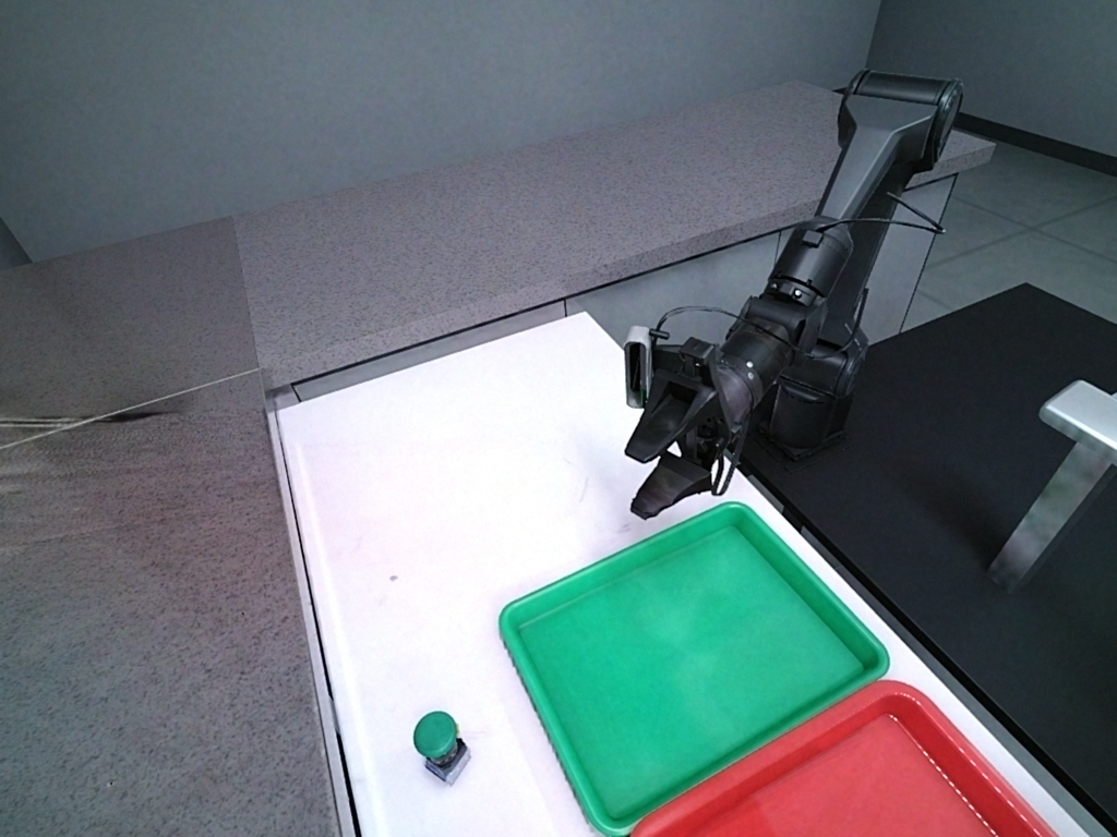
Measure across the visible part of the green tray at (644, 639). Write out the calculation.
Physical size ≈ 32.8 cm
Opposite edges: (547, 732), (811, 567)
Size in pixels = √((811 − 547)² + (732 − 567)²) = 311 px
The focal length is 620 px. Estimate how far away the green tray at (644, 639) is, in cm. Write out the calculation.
Distance from the camera = focal length × physical size ÷ size in pixels = 620 × 32.8 ÷ 311 = 65.4 cm
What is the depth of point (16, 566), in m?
0.671
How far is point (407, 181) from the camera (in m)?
1.388
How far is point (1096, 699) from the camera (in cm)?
58.7
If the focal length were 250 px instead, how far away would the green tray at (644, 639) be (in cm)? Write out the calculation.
Distance from the camera = focal length × physical size ÷ size in pixels = 250 × 32.8 ÷ 311 = 26.4 cm
